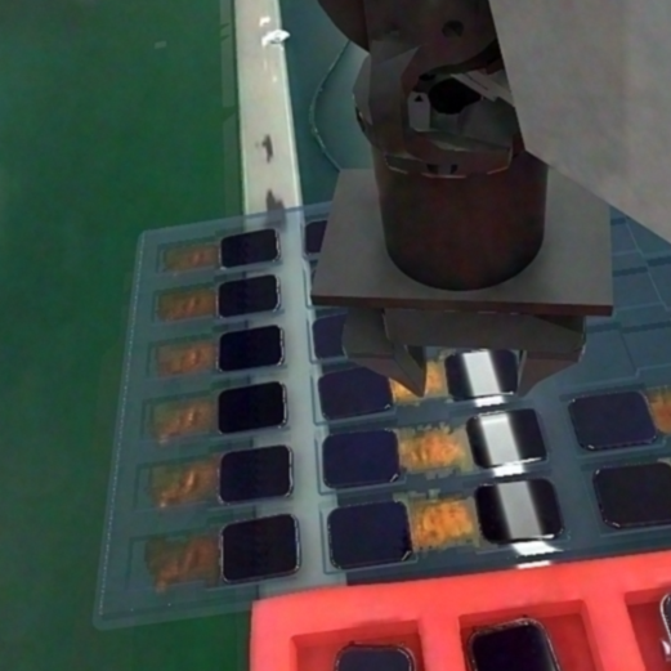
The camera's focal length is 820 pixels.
What's the length of the vector from the spot at column 538, row 35 to the spot at column 271, row 635? Use mm. Tell me briefly.
Answer: Estimated: 279 millimeters.
Distance from the spot at column 59, row 644 to the spot at column 527, row 162? Use mm. Tell me briefly.
Answer: Roughly 315 millimeters in a straight line.
Measured from the camera, is the spot at column 538, row 35 farther than the spot at column 59, row 644? (yes/no)
Answer: No.
Which is farther from the spot the photo was taken from, the spot at column 520, row 461 or the spot at column 527, row 162? Tell me briefly.
Answer: The spot at column 520, row 461, by depth.
